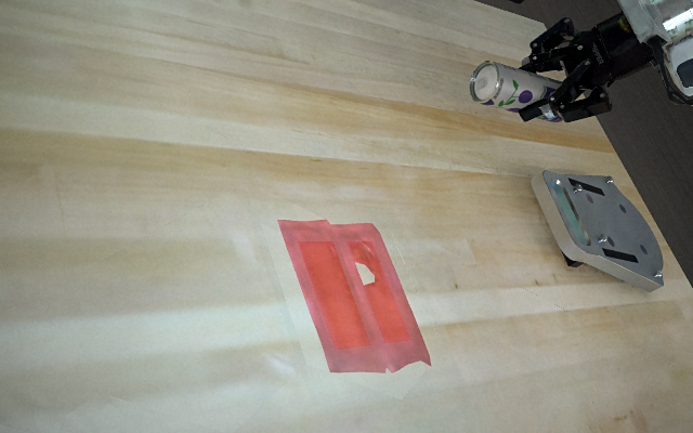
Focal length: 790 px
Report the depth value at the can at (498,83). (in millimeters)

943

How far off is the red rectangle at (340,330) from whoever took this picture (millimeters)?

725

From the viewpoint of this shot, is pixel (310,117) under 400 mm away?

No

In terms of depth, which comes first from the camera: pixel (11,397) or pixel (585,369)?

pixel (11,397)

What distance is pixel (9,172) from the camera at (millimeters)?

605

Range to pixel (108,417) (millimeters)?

549

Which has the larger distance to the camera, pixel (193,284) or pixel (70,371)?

pixel (193,284)

